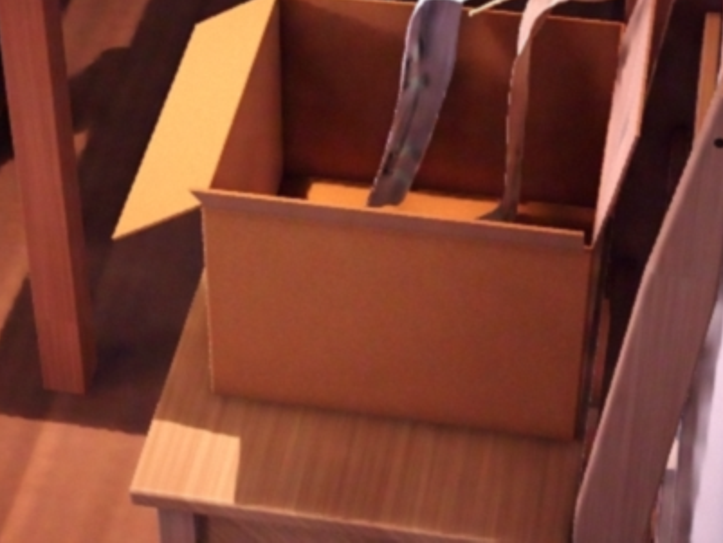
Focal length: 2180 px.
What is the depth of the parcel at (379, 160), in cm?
201.6
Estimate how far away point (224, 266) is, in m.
1.818
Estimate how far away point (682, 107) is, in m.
1.948
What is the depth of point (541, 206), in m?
2.098
